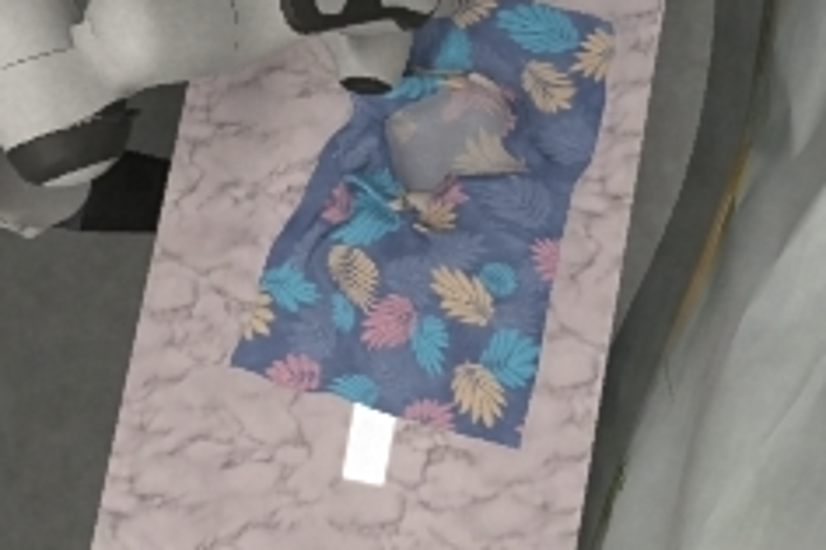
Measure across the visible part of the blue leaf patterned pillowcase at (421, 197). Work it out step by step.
True size ~ 38.4 cm
Edge pixels: (315, 170), (563, 234)
Size in pixels = sqrt((563 - 315)**2 + (234 - 170)**2) = 256 px
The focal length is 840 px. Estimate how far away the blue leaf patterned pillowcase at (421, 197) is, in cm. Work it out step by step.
Depth = focal length * true size / size in pixels = 840 * 38.4 / 256 = 126.0 cm
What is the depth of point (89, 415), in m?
1.994
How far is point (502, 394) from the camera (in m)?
1.238
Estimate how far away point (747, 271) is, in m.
1.111
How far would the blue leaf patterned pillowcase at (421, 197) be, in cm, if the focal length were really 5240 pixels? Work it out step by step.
Depth = focal length * true size / size in pixels = 5240 * 38.4 / 256 = 786.0 cm
